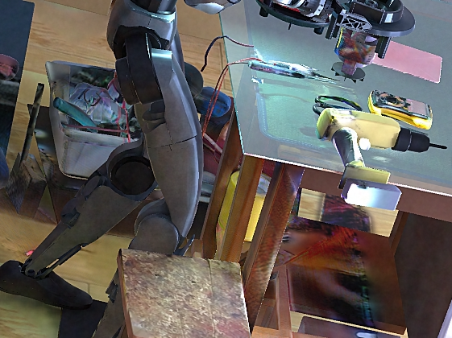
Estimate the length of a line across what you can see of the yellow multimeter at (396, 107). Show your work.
True size ≈ 12.3 cm
Edge pixels: (368, 100), (431, 117)
Size in pixels = √((431 − 368)² + (117 − 100)²) = 65 px
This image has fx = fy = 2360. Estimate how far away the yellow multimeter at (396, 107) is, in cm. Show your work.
Distance = focal length × true size ÷ size in pixels = 2360 × 12.3 ÷ 65 = 446.6 cm
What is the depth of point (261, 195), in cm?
487.1
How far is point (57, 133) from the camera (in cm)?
501.2
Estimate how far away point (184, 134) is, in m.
4.317
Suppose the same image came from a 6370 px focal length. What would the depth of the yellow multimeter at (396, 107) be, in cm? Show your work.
Distance = focal length × true size ÷ size in pixels = 6370 × 12.3 ÷ 65 = 1205.4 cm
